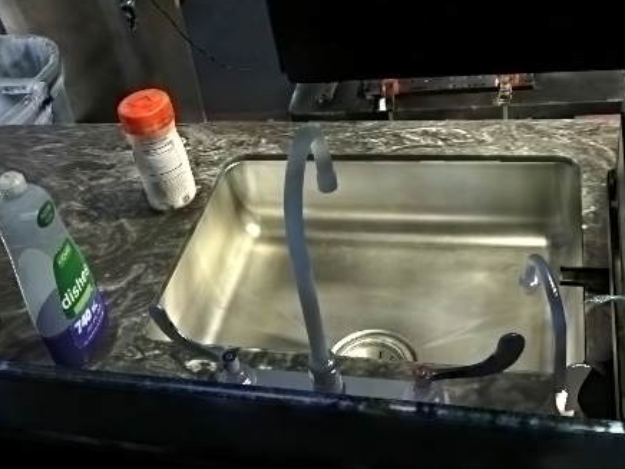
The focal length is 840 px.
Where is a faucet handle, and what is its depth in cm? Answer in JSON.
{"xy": [422, 380], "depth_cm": 82.4}
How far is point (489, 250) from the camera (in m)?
1.248
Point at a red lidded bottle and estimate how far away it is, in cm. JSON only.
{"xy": [165, 162], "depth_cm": 117.8}
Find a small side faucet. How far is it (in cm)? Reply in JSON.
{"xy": [528, 274], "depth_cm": 83.0}
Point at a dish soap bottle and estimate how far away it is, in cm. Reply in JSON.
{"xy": [70, 336], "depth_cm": 97.6}
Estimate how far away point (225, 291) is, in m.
1.277
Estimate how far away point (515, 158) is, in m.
1.189
